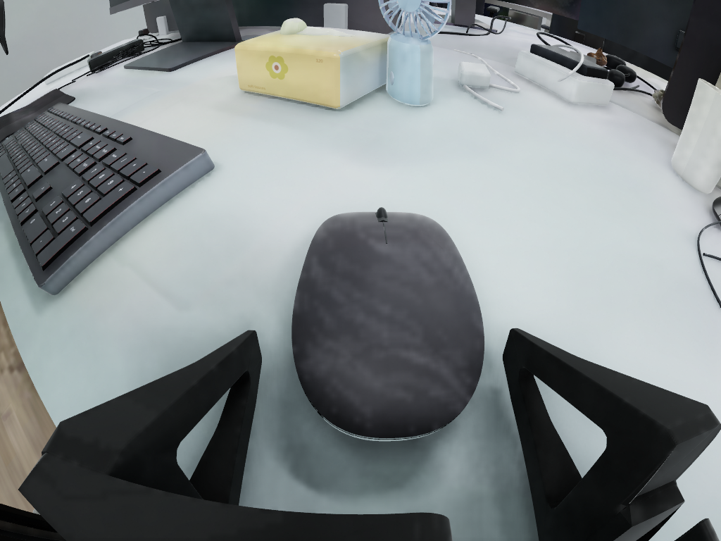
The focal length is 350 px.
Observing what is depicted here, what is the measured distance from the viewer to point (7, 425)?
70.4 cm

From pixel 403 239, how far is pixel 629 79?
0.67 m

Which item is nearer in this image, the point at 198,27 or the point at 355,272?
the point at 355,272

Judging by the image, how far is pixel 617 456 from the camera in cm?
5.5

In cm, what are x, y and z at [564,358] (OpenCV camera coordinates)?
(5.5, 2.4, 8.3)

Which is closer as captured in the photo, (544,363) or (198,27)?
(544,363)

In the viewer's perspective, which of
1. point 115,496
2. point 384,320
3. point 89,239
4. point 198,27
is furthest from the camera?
point 198,27

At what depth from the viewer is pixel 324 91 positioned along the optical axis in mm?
268

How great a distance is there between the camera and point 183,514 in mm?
36

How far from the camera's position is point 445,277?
0.12 metres

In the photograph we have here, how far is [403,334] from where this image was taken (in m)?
0.10

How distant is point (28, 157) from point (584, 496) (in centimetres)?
47.8

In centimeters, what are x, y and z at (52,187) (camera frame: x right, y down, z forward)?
(-24.0, -6.5, 19.8)

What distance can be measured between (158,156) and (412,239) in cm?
18.7

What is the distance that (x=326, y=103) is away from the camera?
276 mm

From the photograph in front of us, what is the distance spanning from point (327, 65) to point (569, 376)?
0.27 metres

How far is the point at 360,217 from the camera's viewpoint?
0.506ft
